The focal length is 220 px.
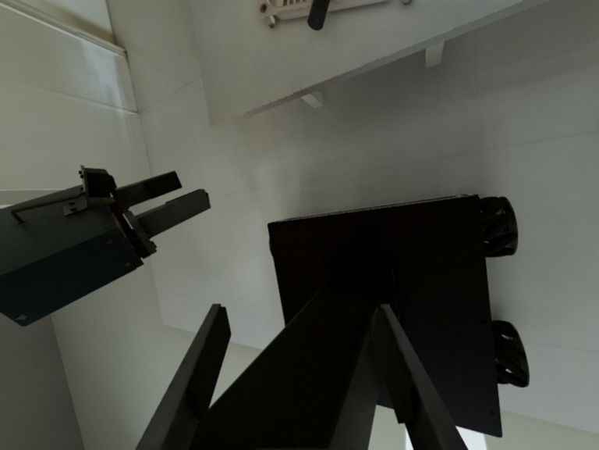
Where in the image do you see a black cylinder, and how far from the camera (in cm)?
(315, 21), 36.6 cm

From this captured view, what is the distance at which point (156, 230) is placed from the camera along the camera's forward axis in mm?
226

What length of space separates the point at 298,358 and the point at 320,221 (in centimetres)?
39.0

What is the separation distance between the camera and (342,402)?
0.767 ft

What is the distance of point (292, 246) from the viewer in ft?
2.26

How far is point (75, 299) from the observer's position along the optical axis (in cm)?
17.9

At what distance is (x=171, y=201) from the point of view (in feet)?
0.76

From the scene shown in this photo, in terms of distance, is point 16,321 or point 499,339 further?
point 499,339

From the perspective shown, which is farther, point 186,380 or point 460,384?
point 460,384

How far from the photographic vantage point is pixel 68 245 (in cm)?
16.7

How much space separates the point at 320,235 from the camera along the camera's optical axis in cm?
63.9

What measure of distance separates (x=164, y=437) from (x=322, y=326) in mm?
318

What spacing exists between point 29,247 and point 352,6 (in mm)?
536

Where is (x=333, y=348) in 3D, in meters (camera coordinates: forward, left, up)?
(0.305, -0.046, -0.169)

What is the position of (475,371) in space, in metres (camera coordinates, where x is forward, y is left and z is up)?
(0.512, -0.403, -0.335)

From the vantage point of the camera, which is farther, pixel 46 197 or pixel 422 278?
pixel 422 278

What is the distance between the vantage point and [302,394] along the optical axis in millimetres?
240

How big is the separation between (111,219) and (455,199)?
1.894 ft
